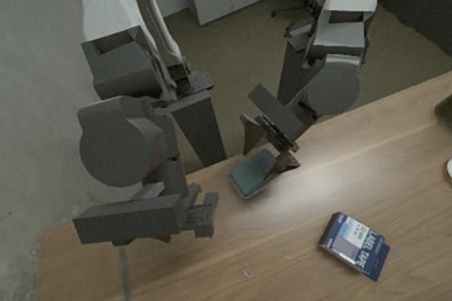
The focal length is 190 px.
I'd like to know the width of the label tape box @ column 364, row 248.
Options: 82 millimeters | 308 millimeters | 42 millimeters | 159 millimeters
82 millimeters
